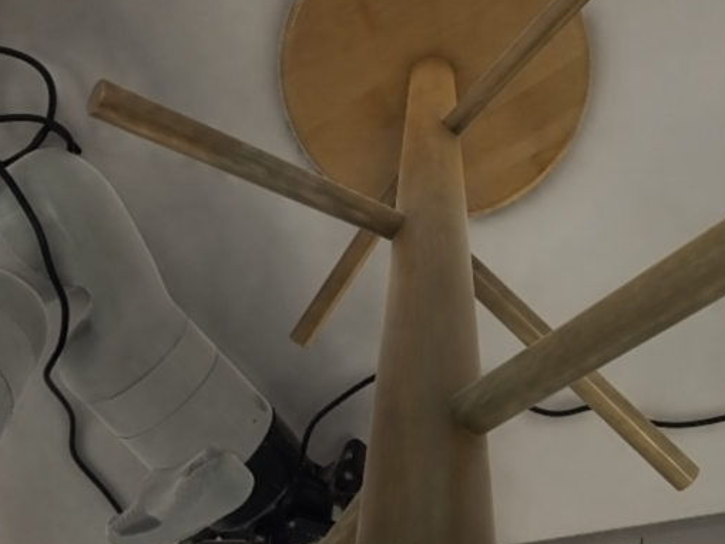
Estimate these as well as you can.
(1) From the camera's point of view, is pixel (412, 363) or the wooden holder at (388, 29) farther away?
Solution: wooden holder at (388, 29)
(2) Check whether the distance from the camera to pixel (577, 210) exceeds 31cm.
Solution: Yes.
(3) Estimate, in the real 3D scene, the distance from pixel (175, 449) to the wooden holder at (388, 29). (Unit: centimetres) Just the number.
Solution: 26
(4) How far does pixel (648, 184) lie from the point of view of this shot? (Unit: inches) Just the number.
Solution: 17
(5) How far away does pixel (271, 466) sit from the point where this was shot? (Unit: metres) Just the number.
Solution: 0.48
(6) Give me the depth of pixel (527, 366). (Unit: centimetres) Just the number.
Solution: 13
